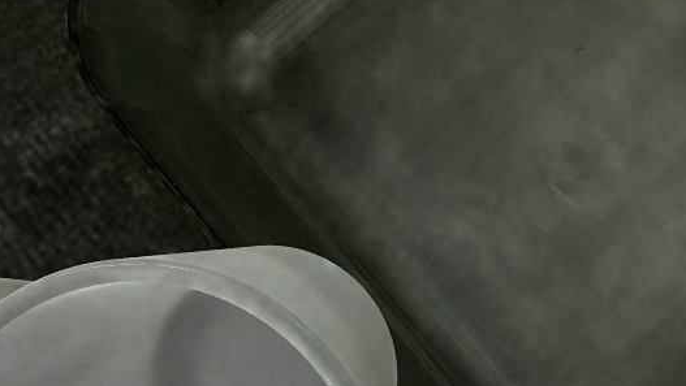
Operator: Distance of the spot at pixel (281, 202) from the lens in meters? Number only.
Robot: 0.324
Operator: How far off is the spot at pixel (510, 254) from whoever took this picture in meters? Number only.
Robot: 0.353
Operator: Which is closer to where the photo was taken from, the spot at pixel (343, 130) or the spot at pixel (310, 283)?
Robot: spot at pixel (310, 283)
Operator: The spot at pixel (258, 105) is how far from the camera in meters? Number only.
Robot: 0.365
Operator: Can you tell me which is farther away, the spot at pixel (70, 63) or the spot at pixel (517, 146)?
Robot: spot at pixel (517, 146)
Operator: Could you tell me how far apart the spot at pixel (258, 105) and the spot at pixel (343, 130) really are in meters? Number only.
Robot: 0.045
